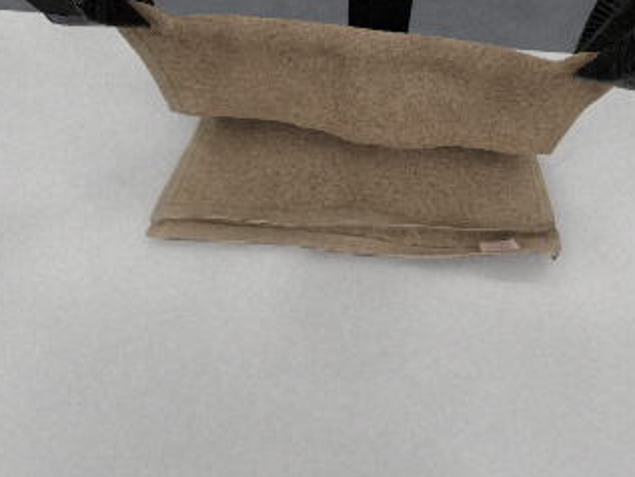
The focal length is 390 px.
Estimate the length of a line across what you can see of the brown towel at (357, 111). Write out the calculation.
Actual span ≈ 16.6 cm
Edge pixels: (342, 254), (367, 30)
Span in the image = sqrt((367 - 342)^2 + (254 - 30)^2) = 225 px
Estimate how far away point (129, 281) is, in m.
0.28
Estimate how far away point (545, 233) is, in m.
0.33
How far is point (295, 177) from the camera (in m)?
0.34
